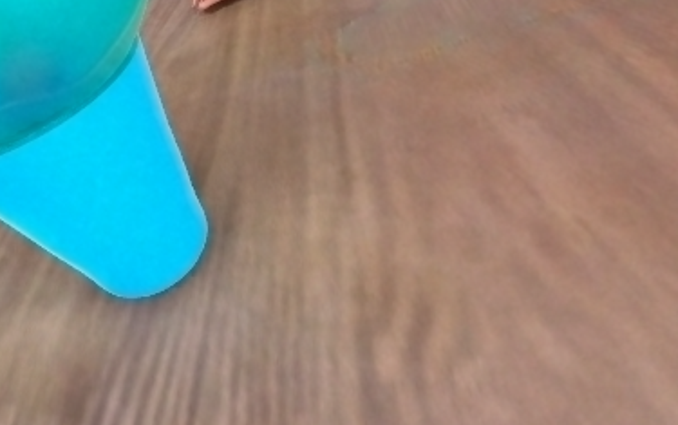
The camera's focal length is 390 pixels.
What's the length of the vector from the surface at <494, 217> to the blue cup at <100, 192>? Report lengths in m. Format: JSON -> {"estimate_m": 0.081}
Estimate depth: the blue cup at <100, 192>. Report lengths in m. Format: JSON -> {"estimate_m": 0.058}
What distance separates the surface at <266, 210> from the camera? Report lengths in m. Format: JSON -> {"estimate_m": 0.103}
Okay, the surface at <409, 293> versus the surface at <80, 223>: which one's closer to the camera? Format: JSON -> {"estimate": "surface at <80, 223>"}
